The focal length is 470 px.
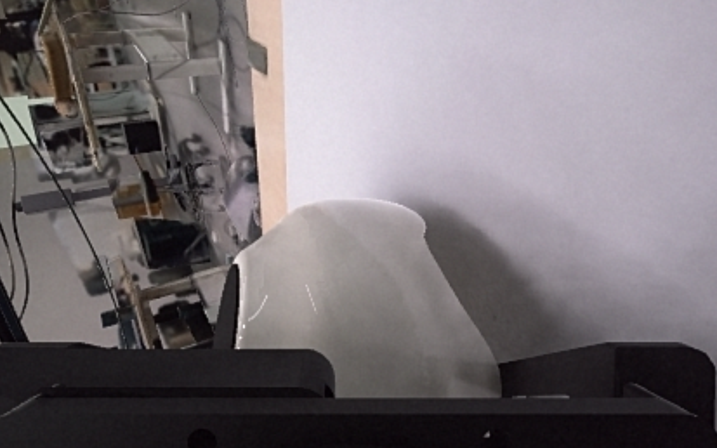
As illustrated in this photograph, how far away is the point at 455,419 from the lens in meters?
0.063

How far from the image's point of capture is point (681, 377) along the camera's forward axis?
0.095 m

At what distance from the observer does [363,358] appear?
129mm

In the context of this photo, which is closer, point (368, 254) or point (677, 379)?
point (677, 379)

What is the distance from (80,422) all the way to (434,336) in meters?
0.096

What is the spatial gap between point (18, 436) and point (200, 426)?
25 mm

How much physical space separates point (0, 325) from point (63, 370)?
1.038m

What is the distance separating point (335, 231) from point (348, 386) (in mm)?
50

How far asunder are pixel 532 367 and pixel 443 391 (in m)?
0.025

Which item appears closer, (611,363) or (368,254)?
(611,363)

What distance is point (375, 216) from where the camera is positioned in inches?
6.44

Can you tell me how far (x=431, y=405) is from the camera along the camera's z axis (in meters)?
0.066

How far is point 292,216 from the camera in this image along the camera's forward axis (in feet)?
0.585

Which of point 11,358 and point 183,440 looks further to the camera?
point 11,358

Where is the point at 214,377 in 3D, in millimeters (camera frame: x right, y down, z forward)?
(-24, 26, 76)

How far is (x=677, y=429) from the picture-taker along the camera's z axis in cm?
6.5

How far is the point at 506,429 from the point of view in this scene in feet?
0.209

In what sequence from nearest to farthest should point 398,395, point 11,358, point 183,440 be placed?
point 183,440 < point 11,358 < point 398,395

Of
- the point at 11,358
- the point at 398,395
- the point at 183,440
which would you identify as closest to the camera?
the point at 183,440

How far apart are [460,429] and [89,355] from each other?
6.8 cm

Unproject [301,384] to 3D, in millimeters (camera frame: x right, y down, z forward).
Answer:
(-9, 24, 69)

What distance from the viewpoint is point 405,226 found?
6.33 inches

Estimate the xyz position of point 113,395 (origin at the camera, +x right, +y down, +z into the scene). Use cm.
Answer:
(-3.7, 2.6, 6.7)
